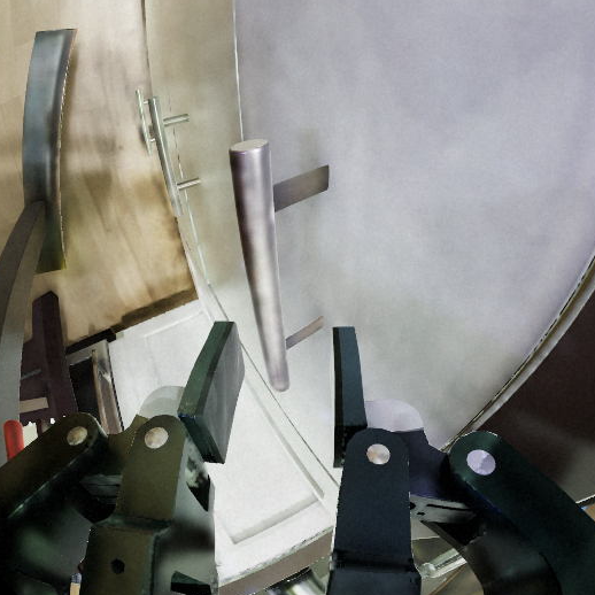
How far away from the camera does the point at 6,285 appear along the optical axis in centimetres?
30.8

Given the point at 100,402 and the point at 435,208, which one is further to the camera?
the point at 100,402

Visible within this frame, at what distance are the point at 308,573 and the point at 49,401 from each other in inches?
33.86

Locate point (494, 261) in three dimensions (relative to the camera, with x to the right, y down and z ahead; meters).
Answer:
(0.043, -0.007, 0.057)

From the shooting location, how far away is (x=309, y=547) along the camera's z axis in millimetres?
452

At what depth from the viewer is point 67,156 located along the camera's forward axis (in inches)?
22.48

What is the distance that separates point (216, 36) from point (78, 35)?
71.0 centimetres

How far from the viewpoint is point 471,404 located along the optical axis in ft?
0.27

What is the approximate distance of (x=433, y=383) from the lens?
94mm

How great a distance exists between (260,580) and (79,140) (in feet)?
3.45

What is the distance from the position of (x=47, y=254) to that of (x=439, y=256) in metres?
0.90

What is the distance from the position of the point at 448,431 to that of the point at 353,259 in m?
0.07

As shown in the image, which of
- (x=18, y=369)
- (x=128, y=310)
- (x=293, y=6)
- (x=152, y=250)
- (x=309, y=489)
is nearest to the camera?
(x=293, y=6)

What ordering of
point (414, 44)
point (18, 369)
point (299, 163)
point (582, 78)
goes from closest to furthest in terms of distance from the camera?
point (582, 78), point (414, 44), point (299, 163), point (18, 369)

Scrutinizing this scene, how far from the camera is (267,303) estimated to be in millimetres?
110

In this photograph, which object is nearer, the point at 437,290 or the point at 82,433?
the point at 82,433

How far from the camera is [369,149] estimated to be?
7.6 cm

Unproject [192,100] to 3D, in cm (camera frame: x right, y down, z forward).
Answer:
(-9.7, -17.1, 21.9)

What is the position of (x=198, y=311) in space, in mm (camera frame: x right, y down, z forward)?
(-311, 48, 923)

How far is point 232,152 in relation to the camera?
0.237 feet

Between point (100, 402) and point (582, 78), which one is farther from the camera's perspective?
point (100, 402)

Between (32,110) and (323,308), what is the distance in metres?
0.77

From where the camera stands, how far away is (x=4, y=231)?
56.0 centimetres
